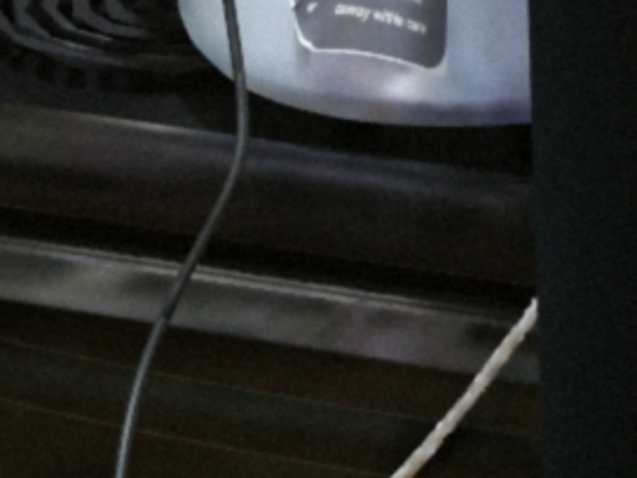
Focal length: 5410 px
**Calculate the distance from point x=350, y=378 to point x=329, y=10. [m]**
0.16 m

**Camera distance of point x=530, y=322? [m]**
2.12 m

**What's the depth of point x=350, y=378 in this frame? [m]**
2.22 m

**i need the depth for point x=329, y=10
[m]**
2.18 m

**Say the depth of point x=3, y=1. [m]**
2.45 m

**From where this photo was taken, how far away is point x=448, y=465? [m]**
2.15 m

